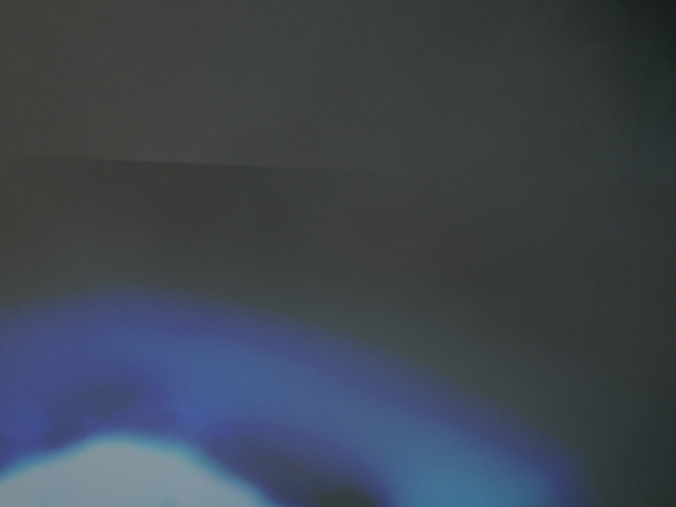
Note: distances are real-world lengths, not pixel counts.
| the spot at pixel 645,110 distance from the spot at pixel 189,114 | 0.3 m. |
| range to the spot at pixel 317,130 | 2.1 m. |
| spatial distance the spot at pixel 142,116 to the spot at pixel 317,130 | 0.1 m. |
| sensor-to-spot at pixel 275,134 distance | 2.1 m. |
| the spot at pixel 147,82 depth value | 2.1 m. |
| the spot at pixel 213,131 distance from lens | 2.1 m. |
